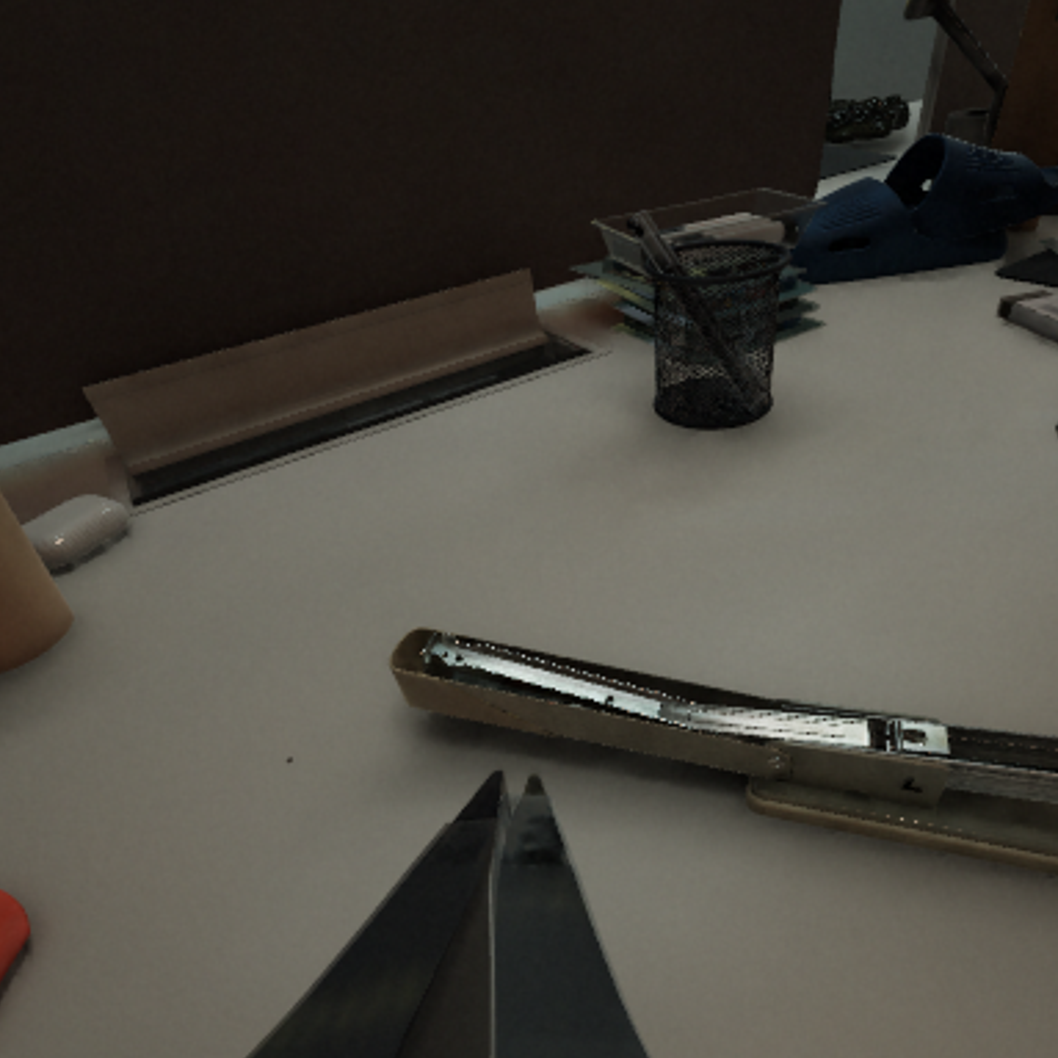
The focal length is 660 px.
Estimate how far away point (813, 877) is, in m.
0.213
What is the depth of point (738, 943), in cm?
20.0
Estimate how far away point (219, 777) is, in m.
0.266
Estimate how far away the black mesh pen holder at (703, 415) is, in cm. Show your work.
True size ~ 12.8 cm
Opposite edges: (716, 241), (728, 427)
Size in pixels = sqrt((728 - 716)**2 + (427 - 241)**2) = 186 px
Depth = focal length * true size / size in pixels = 660 * 12.8 / 186 = 45.4 cm
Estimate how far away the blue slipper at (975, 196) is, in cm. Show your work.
True size ~ 15.7 cm
Opposite edges: (886, 174), (1043, 213)
Size in pixels = sqrt((1043 - 886)**2 + (213 - 174)**2) = 162 px
Depth = focal length * true size / size in pixels = 660 * 15.7 / 162 = 64.0 cm
